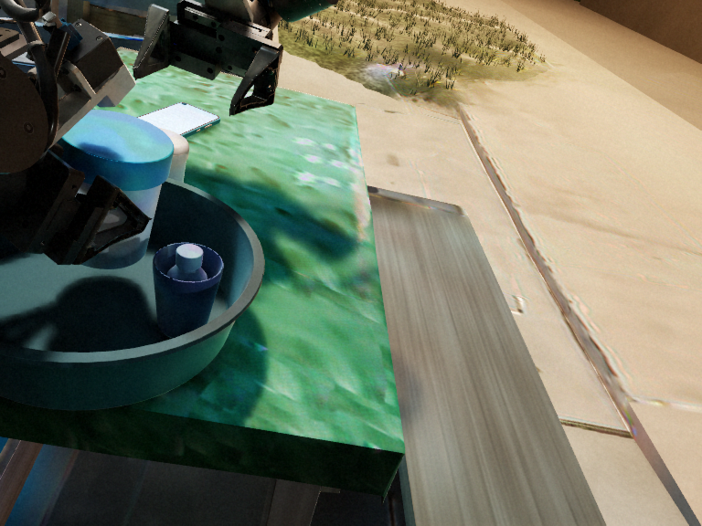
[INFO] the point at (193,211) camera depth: 54.5 centimeters
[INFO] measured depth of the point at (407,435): 67.3 centimeters
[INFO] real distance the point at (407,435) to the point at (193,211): 37.1 centimeters
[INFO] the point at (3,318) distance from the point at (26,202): 14.0 centimeters
